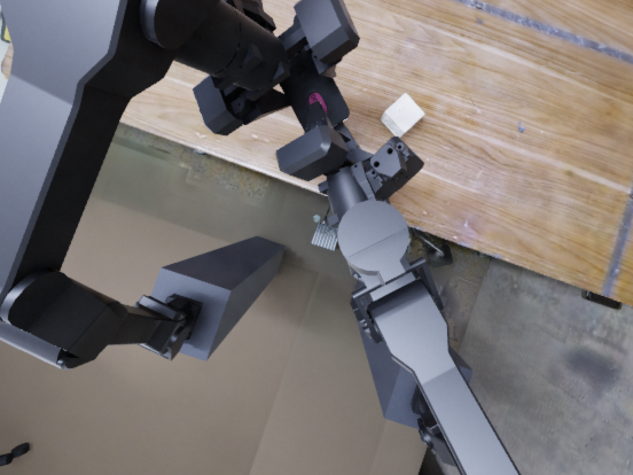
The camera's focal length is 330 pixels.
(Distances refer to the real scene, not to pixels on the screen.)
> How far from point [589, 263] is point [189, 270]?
32.0 in
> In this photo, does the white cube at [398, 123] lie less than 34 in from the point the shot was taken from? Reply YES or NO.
YES
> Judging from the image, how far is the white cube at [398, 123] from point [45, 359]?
21.6 in
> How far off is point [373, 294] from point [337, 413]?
57.7 in
